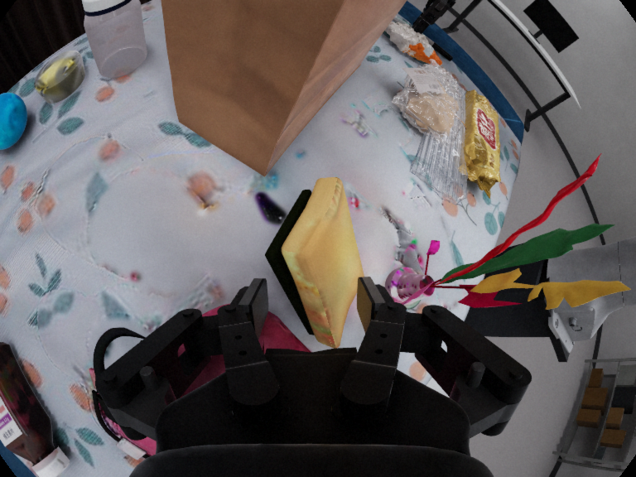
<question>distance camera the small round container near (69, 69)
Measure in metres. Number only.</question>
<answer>0.144</answer>
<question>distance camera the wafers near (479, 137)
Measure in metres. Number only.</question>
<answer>0.278</answer>
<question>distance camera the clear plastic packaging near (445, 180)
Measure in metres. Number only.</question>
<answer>0.257</answer>
